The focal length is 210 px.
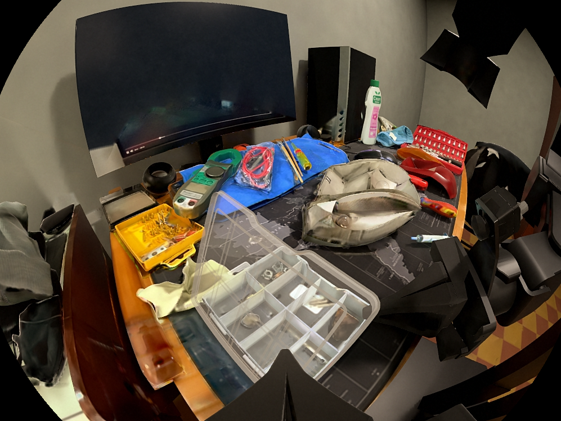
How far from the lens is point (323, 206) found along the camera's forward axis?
0.27 m

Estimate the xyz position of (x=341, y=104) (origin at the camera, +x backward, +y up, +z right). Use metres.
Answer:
(-0.611, 0.347, 0.200)

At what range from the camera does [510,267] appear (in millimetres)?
92

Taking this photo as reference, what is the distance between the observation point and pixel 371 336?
0.551 ft

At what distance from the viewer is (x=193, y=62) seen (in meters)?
0.33

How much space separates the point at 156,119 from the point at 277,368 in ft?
1.40

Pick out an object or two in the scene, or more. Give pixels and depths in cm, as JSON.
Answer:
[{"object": "clear plastic parts organizer", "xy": [270, 308], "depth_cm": 10.8}, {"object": "clamp meter", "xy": [187, 200], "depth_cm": 28.0}, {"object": "red socket set case", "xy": [454, 168], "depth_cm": 50.0}, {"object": "desk monitor", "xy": [215, 91], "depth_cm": 38.6}]

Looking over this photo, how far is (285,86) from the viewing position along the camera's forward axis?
49.6 centimetres

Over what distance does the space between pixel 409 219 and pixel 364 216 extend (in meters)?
0.06

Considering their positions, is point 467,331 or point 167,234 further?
point 167,234

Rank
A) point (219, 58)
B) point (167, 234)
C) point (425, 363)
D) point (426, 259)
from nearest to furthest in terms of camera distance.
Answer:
point (426, 259), point (167, 234), point (219, 58), point (425, 363)

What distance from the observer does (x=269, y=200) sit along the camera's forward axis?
37.4cm

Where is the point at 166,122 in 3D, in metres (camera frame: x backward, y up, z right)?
(-0.345, 0.172, -0.223)

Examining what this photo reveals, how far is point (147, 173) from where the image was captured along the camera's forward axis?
1.201ft

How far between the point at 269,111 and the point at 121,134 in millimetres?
352

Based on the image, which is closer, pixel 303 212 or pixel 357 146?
pixel 303 212

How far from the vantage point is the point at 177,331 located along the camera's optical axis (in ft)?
0.56

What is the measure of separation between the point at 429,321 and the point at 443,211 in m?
0.27
